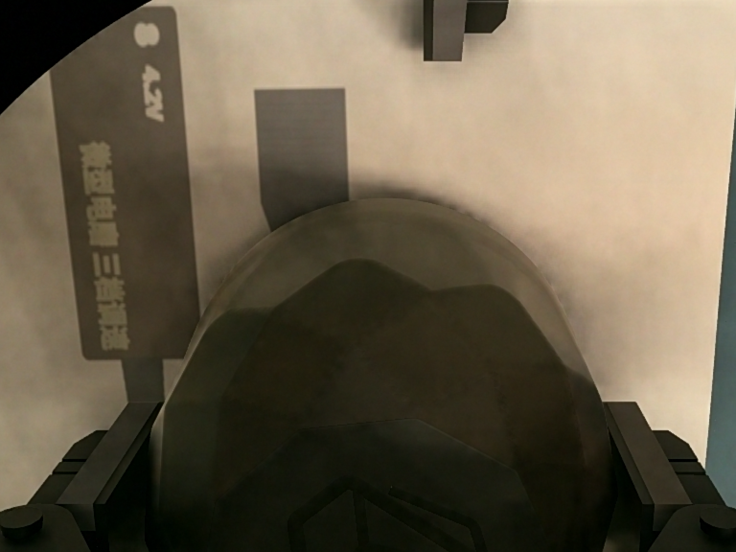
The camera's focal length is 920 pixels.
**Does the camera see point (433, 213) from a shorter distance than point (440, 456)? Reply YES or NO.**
NO

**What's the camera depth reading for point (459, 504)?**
approximately 11.6 centimeters

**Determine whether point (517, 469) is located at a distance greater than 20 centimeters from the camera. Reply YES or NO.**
NO

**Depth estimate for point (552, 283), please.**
approximately 18.1 centimeters

